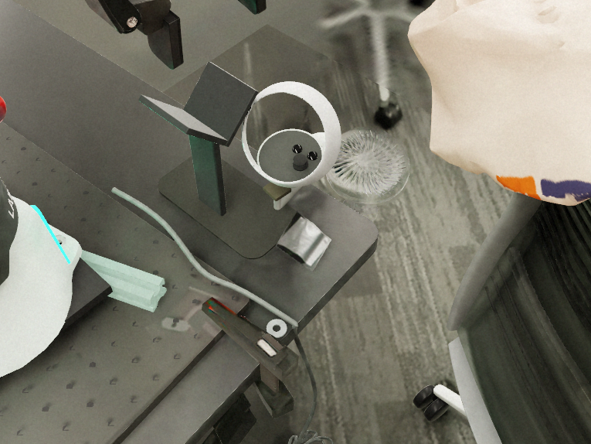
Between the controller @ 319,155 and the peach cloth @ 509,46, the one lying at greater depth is the controller.
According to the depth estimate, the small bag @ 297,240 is 67.7 cm from the camera.
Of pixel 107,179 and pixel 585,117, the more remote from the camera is pixel 107,179.
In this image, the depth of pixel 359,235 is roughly 68.4 cm.
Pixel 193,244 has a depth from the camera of 67.8 cm.
